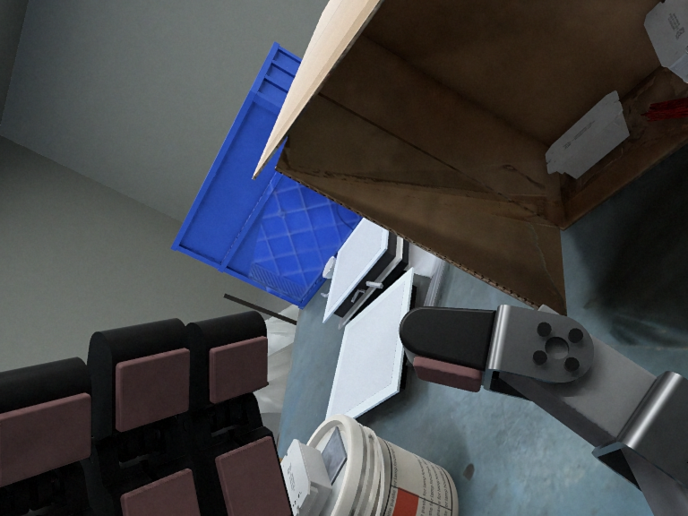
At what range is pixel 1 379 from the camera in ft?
0.47

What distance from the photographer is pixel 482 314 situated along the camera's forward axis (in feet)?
0.56

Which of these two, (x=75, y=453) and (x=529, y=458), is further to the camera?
(x=529, y=458)

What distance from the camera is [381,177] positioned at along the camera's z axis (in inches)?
16.25

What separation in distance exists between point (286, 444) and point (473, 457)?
1.651 ft

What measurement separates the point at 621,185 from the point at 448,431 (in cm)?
26.8

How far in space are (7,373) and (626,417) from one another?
0.16 m

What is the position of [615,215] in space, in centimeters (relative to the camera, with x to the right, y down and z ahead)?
(22.2, -3.5, 46.5)

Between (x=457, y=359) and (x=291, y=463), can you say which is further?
(x=291, y=463)

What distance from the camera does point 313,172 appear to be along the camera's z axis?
1.228ft

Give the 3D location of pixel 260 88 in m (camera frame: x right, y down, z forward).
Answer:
(-0.138, -0.279, 0.938)

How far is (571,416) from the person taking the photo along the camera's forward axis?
162 millimetres

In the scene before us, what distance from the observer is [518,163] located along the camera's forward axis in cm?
53.4

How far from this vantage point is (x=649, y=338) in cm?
38.1

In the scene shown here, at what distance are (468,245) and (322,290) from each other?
0.75m

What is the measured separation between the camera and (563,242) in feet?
1.68

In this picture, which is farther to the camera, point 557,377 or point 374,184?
point 374,184

